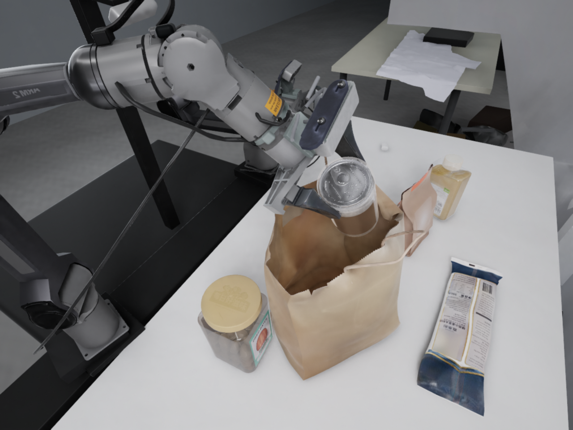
Check: the food package at x=455, y=363 nearer than 20 centimetres to camera?
no
Find the distance between the can at x=335, y=188 and the camera.
40.5 centimetres
camera to the surface at x=523, y=409 distance pls
50.6 centimetres
Tell me the distance from the viewpoint to the jar at x=234, y=324.
46.0 centimetres
Looking at this photo, what's the depth of the surface at x=513, y=176?
92.5 centimetres
Please tell me the depth of the surface at x=101, y=224 as seen from the camera.
93.3 centimetres
From where the camera sits, does the surface at x=529, y=77 lie nearer than the surface at x=33, y=359?
yes
What's the as-the-crow-flies distance from the food package at x=455, y=363 to the surface at x=529, y=77?
100.9 centimetres
